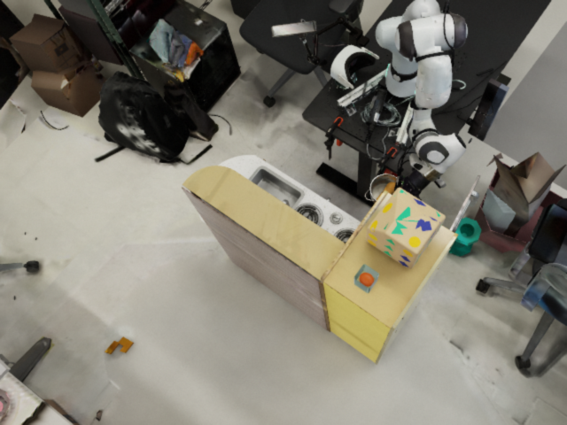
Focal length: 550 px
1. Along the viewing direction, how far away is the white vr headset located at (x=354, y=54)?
Roughly 2.29 m.
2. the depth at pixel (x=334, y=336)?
Roughly 2.73 m.
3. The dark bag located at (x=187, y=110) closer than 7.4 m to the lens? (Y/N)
Y.
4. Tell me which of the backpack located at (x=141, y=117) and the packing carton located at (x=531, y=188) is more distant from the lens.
The backpack.
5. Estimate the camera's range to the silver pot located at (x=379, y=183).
Roughly 2.23 m.
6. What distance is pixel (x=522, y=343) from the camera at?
Roughly 2.63 m.
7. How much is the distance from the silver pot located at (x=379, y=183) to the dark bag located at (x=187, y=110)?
Roughly 1.26 m.
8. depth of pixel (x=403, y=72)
Roughly 2.18 m.
